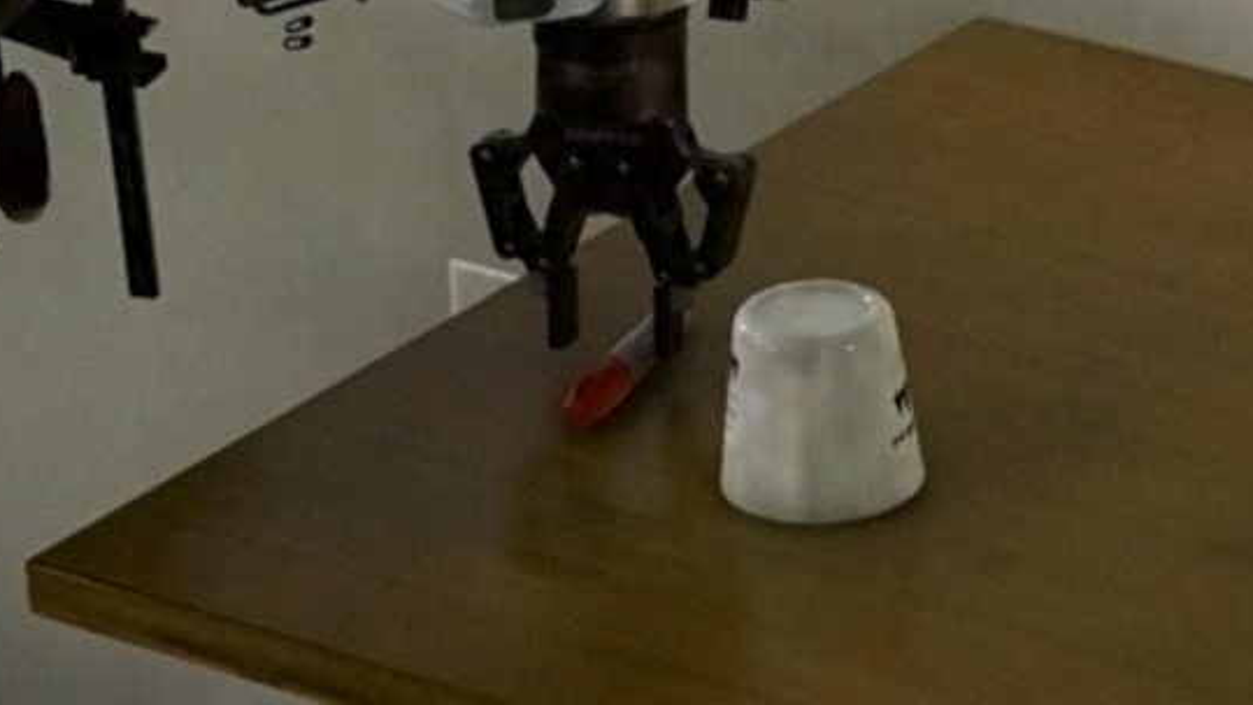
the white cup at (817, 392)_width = 0.09 m.
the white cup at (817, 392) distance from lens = 4.12 m.
